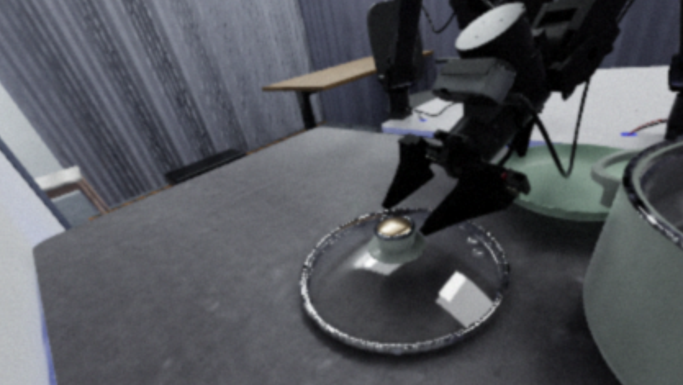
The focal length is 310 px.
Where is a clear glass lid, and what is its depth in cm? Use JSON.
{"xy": [436, 284], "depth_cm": 29.9}
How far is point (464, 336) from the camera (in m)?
0.27
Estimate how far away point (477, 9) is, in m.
0.45
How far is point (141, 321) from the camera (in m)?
0.36
